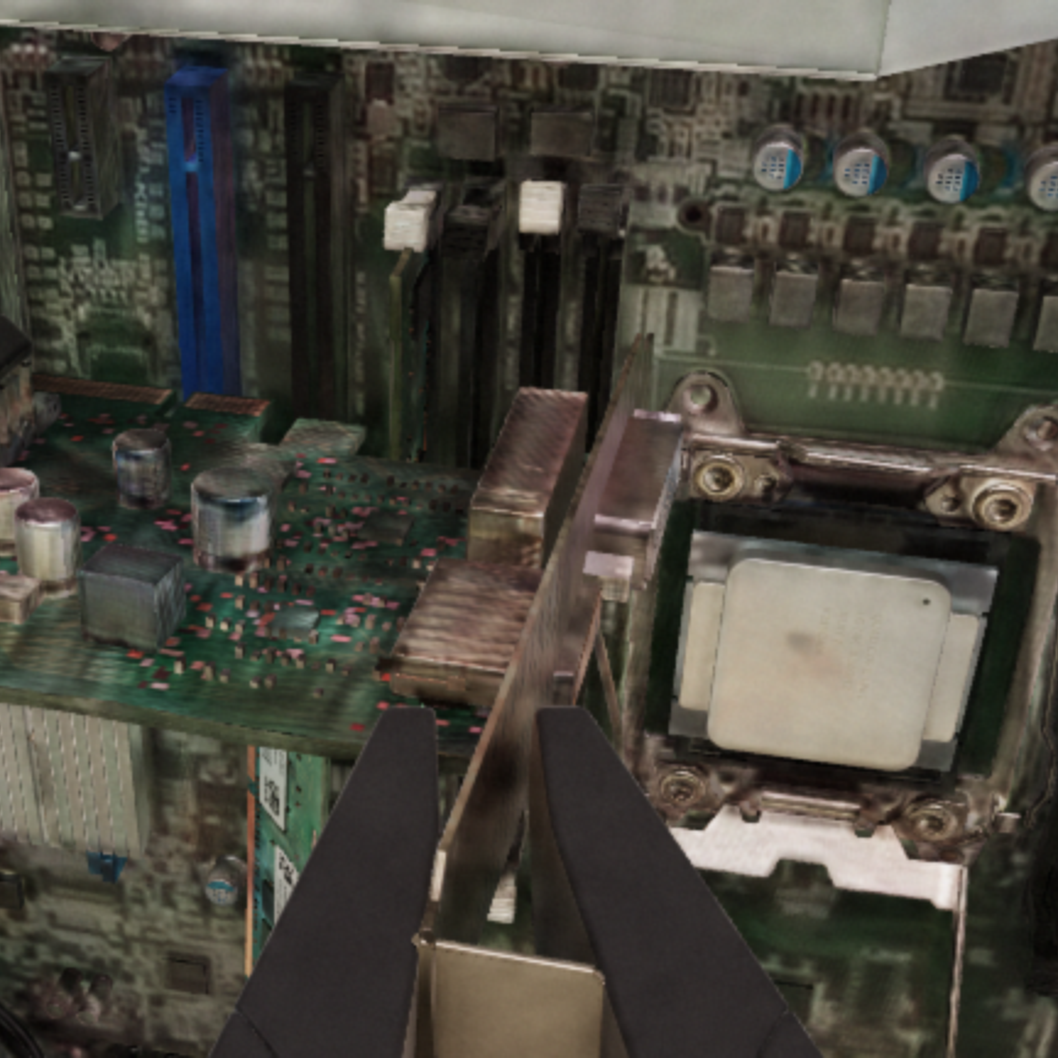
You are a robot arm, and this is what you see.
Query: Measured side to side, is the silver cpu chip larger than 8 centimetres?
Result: No
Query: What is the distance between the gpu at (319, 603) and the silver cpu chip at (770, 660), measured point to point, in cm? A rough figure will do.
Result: 16
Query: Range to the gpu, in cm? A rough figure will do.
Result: 17
